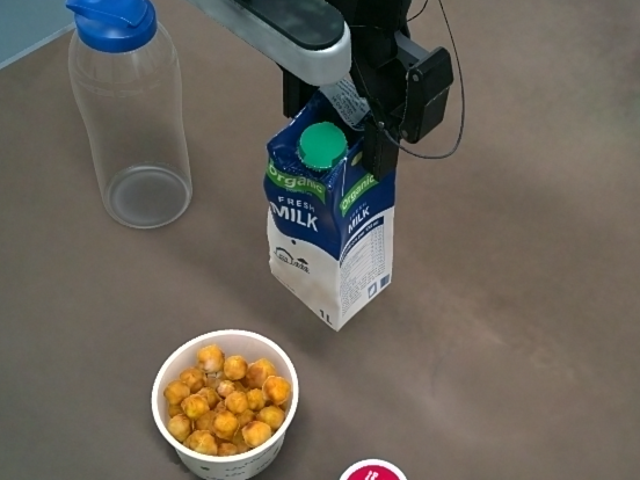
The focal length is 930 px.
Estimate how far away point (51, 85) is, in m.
1.016
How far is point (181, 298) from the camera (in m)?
0.874
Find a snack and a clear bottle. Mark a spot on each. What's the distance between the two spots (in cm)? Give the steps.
Snack: pixel (262, 368), depth ≈ 77.3 cm
Clear bottle: pixel (144, 113), depth ≈ 78.7 cm
Offset in the image plane ≈ 23.7 cm
Depth offset = 78.7 - 77.3 = 1.4 cm
Total distance = √(offset in the image plane² + depth offset²) = √(23.7² + 1.4²) = 23.7 cm
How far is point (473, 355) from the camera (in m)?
0.879
